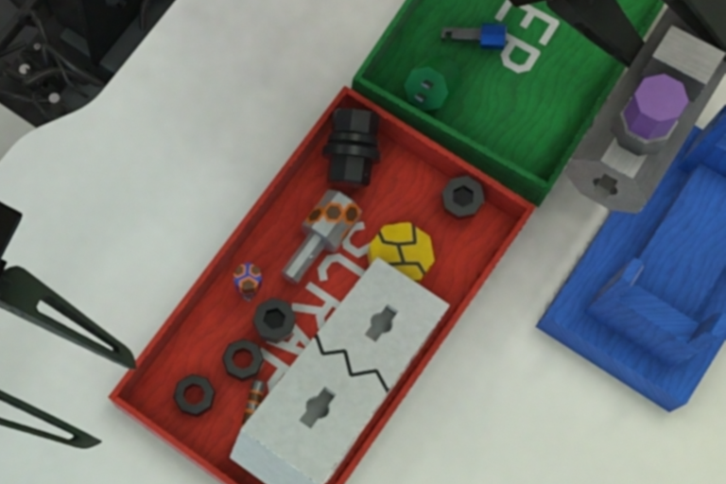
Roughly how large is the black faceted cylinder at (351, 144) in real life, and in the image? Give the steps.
Actual size ≈ 5.0 cm
Edge pixels: (351, 108), (351, 188)
Apparent size = 188 - 108 = 80 px
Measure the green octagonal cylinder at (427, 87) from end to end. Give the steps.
Actual size ≈ 3.8 cm
Edge pixels: (412, 103), (453, 61)
Apparent size = √((453 - 412)² + (103 - 61)²) = 59 px
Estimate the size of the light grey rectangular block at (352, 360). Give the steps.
Actual size ≈ 15.2 cm
Edge pixels: (264, 482), (412, 279)
Apparent size = √((412 - 264)² + (482 - 279)²) = 251 px
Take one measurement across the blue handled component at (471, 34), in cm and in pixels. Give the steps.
Actual size ≈ 4.3 cm
Edge pixels: (441, 32), (505, 37)
Apparent size = √((505 - 441)² + (37 - 32)²) = 64 px
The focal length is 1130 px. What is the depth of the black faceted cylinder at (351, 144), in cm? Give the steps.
Distance = focal length · actual size / apparent size = 1130 · 5.0 / 80 = 70.6 cm
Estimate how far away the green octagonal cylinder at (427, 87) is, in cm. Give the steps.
Distance = focal length · actual size / apparent size = 1130 · 3.8 / 59 = 72.8 cm
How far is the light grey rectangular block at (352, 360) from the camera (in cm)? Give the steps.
Distance = focal length · actual size / apparent size = 1130 · 15.2 / 251 = 68.4 cm
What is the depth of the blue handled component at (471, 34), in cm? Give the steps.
Distance = focal length · actual size / apparent size = 1130 · 4.3 / 64 = 75.9 cm
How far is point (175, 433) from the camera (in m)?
0.694
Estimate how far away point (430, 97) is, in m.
0.723
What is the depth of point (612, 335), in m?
0.677
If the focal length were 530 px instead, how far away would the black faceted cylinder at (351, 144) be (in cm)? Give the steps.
Distance = focal length · actual size / apparent size = 530 · 5.0 / 80 = 33.1 cm
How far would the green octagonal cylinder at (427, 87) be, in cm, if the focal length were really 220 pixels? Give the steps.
Distance = focal length · actual size / apparent size = 220 · 3.8 / 59 = 14.2 cm
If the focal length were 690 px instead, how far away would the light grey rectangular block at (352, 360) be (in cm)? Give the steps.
Distance = focal length · actual size / apparent size = 690 · 15.2 / 251 = 41.8 cm
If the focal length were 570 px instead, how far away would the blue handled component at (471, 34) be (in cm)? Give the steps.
Distance = focal length · actual size / apparent size = 570 · 4.3 / 64 = 38.3 cm
